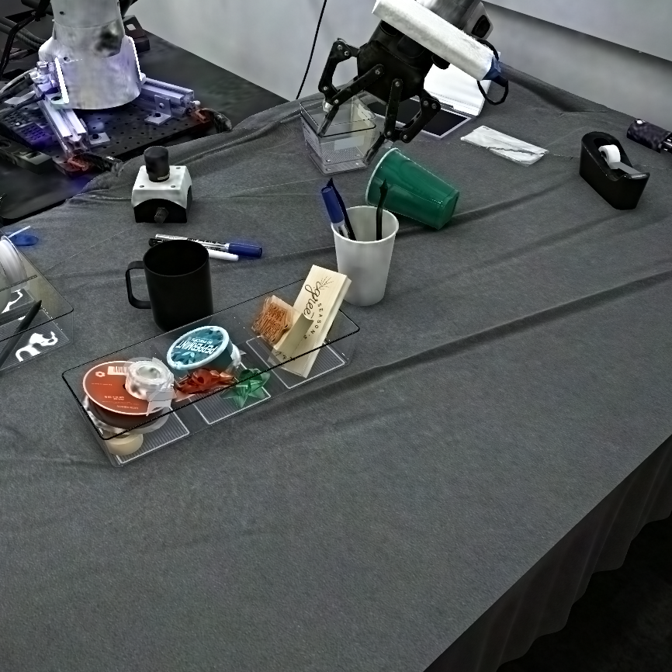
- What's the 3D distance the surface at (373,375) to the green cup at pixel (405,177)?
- 37.3 cm
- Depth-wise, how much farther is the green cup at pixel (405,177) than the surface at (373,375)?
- 23.2 cm
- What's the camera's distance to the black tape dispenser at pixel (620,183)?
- 134.4 cm
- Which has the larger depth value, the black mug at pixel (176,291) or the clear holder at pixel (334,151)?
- the clear holder
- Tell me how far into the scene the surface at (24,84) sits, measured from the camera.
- 155.2 cm
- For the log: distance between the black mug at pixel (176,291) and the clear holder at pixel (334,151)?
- 46.7 cm
